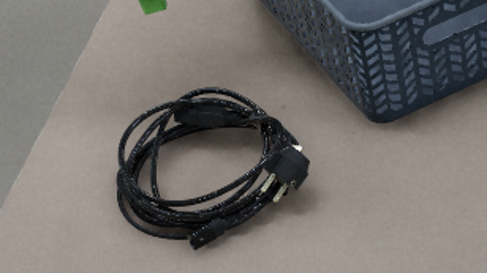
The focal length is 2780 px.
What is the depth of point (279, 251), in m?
2.540
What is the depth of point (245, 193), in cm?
260.9
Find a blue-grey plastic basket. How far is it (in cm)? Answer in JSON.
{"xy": [456, 32], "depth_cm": 274.0}
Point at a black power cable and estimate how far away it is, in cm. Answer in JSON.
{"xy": [275, 164], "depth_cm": 255.8}
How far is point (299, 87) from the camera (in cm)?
271.7
